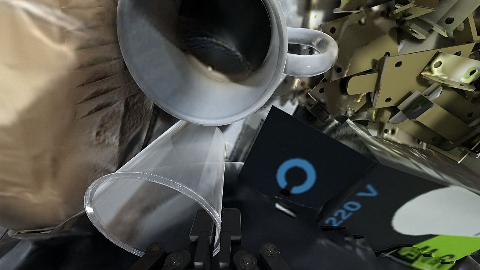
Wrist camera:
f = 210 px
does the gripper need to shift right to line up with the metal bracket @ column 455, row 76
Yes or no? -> yes
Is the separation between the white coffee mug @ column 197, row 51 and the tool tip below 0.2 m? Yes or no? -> yes
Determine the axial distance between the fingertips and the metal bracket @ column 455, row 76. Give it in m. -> 0.06 m
